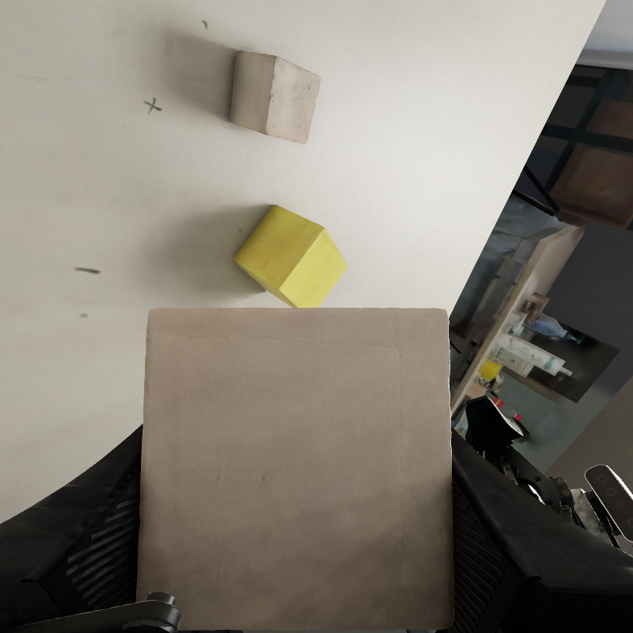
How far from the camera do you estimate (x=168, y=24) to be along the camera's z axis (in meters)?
0.200

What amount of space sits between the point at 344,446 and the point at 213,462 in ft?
0.110

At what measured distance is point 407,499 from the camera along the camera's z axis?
0.088 m

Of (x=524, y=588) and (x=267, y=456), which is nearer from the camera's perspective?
(x=524, y=588)

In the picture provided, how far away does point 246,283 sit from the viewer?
33.2cm

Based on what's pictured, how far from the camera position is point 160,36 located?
20.0 cm

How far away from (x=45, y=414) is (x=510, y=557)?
0.296 meters

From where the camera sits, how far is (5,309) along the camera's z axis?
204mm

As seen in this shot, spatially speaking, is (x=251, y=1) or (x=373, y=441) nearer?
(x=373, y=441)

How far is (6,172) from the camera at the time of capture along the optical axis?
0.586ft

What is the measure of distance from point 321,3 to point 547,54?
0.471 meters

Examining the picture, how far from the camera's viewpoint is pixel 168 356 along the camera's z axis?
0.302 ft

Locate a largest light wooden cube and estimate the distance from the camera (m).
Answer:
(346, 402), 0.091 m

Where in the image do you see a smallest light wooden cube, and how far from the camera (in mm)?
(274, 81), 217 mm

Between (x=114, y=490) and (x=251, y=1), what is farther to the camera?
(x=251, y=1)

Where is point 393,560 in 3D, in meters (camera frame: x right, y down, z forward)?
(0.019, 0.061, 0.086)

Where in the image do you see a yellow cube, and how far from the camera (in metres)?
(299,264), 0.278 metres

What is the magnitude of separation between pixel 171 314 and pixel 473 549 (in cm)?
9.0

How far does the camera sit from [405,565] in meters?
0.086

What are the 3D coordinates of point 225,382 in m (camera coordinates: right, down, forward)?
(-0.024, 0.018, 0.091)
